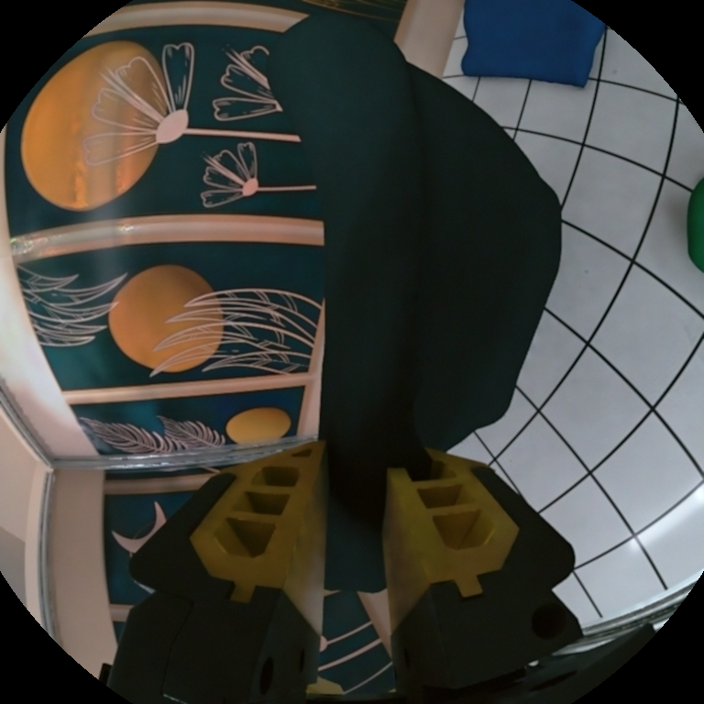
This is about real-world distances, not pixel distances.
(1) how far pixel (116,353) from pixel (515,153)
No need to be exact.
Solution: About 25 inches apart.
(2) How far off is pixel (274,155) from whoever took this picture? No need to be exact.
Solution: Depth: 14 inches.
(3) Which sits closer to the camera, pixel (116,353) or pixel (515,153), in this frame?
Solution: Pixel (515,153), it seems.
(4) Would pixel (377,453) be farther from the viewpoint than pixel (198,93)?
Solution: no
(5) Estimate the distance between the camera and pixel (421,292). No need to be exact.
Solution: About 4 inches from the camera.
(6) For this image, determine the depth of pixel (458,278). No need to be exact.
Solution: Estimated at 4 inches.
